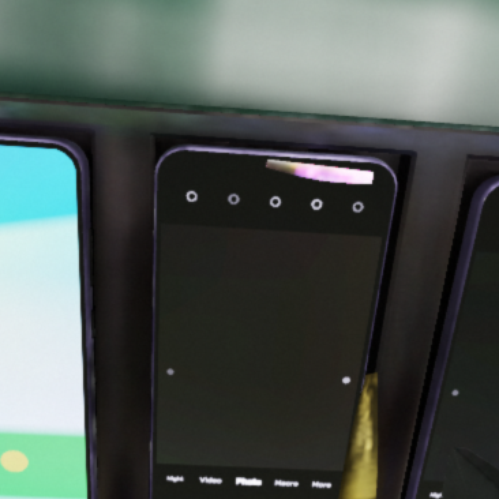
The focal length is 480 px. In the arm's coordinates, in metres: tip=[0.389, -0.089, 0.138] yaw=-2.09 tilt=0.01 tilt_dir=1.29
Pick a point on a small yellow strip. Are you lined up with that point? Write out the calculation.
Small yellow strip: at (360, 438)
Spot straight below the gripper: (229, 309)
Offset right in the image ≈ 0.049 m
Offset up in the image ≈ -0.052 m
Image right, in the arm's axes = (cos(yaw), sin(yaw)) = (cos(-2.09), sin(-2.09)) = (-0.496, -0.868)
Image up, in the arm's axes = (-sin(yaw), cos(yaw)) = (0.868, -0.496)
Move = offset right × image right + offset up × image up = 0.049 × (-0.496, -0.868) + (-0.052) × (0.868, -0.496) = (-0.069, -0.017) m
Goal = tip + move = (0.389, -0.089) + (-0.069, -0.017) = (0.320, -0.106) m
Distance to move = √((-0.069)² + (-0.017)²) = 0.071 m
Lined up (within 0.02 m)? 0.071 ≥ 0.02, so no
